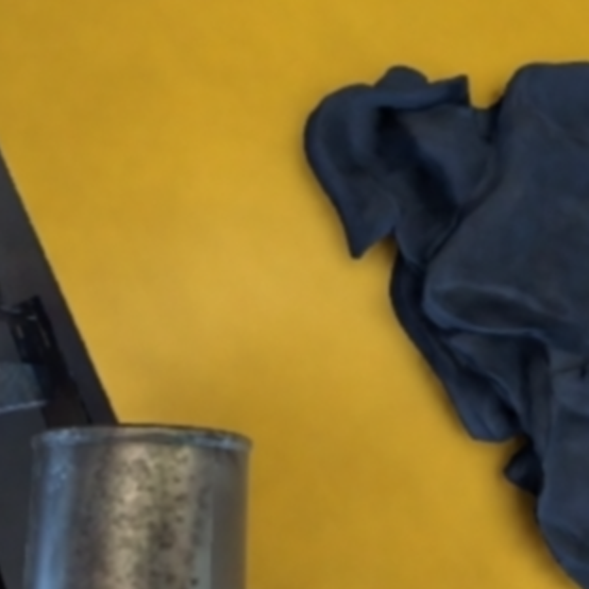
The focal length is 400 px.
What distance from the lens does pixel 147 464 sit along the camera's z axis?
3.28 inches

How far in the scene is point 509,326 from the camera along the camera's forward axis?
255 mm

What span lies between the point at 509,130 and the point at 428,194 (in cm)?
6.2

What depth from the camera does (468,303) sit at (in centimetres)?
25.1

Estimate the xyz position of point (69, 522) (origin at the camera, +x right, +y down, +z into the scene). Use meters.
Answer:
(-0.051, 0.049, 0.077)

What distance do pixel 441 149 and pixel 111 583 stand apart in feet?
0.877

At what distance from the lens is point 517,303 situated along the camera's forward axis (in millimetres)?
261

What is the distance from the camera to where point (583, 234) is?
288mm

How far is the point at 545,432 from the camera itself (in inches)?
9.82

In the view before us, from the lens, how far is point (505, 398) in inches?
10.20

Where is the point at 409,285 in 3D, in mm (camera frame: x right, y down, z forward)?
(49, -8, 259)

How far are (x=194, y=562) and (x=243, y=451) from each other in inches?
1.11

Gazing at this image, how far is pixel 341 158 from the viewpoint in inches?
10.25

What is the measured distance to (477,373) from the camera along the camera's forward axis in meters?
0.256

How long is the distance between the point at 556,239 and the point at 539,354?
6.7 centimetres

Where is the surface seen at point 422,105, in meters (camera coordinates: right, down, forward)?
(0.062, -0.120, 0.280)
